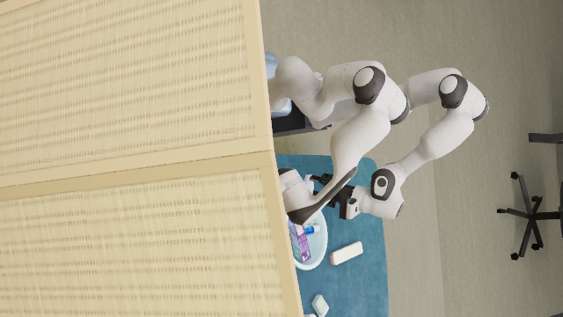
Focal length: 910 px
How far off is the spot at pixel [112, 256] from whoever took this picture?
Options: 2.28m | 4.94m
Answer: 2.28m
The spot at pixel [187, 43] is how far from the camera?
Options: 1.18m | 2.05m
Answer: 2.05m
Is the spot at pixel [66, 193] more remote from the camera than the spot at pixel [270, 134]?
Options: No | Yes
Answer: Yes
What's the camera depth reading for the spot at pixel [378, 211]?
Options: 1.88m | 3.17m
Answer: 3.17m
What's the distance to the spot at pixel [383, 207] from the camera position?
Options: 3.16m | 2.23m
Answer: 3.16m
dist the spot at pixel [378, 211] to the spot at pixel [112, 256]?
Options: 1.18m | 1.84m | 4.48m | 2.87m
Answer: 1.18m
